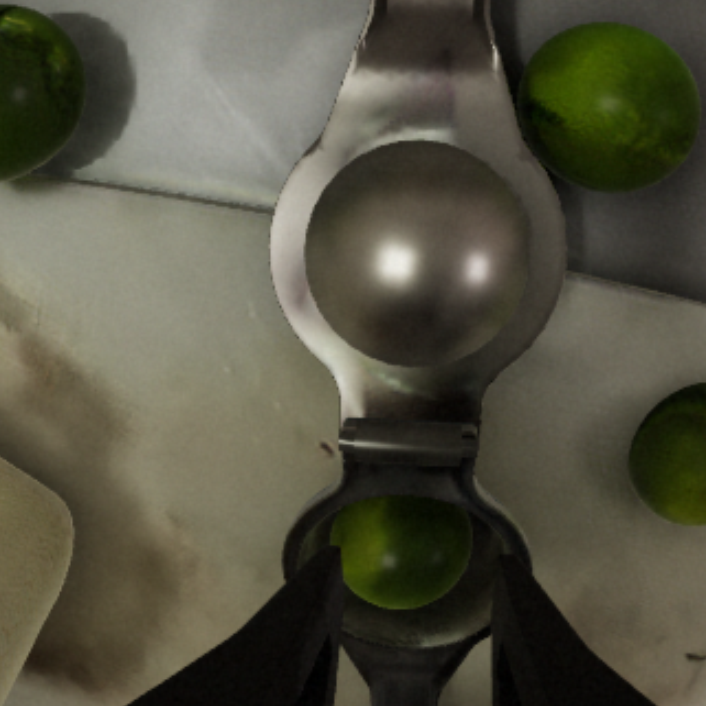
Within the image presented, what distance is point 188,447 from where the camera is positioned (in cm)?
20.1

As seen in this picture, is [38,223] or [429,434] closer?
[429,434]

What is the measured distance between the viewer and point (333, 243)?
13.2 centimetres

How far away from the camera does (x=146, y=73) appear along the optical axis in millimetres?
178

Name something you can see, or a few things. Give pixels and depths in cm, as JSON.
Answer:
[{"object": "green lime", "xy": [590, 91], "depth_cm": 14.2}, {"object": "silver metal citrus squeezer", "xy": [471, 238], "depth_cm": 12.6}]

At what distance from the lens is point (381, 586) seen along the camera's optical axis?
6.78 inches

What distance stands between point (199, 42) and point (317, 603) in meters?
0.15

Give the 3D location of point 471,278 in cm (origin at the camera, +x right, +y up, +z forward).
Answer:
(2.3, 1.5, 12.7)

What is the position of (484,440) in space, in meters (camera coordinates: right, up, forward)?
(0.038, -0.025, 0.188)

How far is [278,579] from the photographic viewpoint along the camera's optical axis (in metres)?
0.21

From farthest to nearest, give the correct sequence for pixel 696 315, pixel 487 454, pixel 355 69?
1. pixel 487 454
2. pixel 696 315
3. pixel 355 69

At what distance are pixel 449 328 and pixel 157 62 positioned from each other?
11.9 cm

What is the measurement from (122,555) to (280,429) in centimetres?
8.2

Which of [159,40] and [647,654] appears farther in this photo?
[647,654]

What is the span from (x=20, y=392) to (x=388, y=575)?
132mm

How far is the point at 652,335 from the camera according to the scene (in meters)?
0.17

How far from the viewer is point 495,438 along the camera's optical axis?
0.19 m

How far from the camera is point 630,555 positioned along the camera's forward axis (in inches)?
7.65
